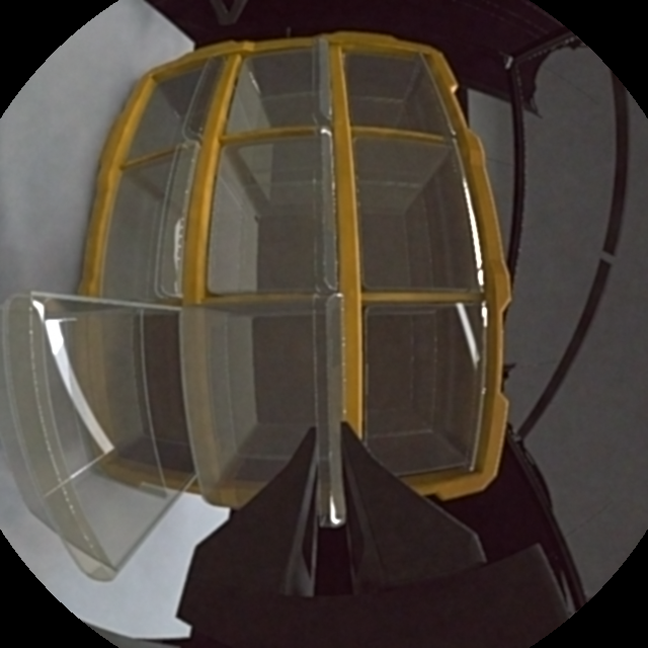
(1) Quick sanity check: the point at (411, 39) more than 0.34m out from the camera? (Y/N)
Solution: Y.
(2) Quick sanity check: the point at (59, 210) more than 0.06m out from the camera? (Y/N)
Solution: Y.
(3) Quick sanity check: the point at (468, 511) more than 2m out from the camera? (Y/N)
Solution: N.
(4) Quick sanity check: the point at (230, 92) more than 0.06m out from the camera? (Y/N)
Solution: Y.
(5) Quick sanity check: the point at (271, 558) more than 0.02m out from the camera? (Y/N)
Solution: Y.
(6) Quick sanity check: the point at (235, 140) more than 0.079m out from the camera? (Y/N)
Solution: Y.
